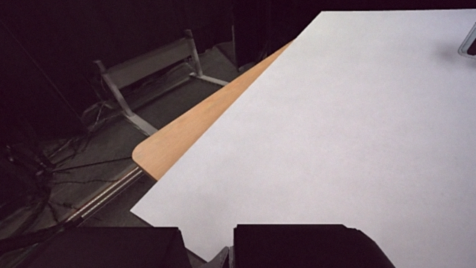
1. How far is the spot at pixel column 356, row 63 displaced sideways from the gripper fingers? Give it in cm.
21.8 right
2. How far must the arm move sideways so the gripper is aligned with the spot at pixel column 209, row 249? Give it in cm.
1.5 left
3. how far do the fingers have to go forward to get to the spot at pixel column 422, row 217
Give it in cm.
1.8
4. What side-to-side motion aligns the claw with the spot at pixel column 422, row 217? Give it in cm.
14.2 right
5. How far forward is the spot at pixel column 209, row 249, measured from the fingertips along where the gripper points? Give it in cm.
0.9
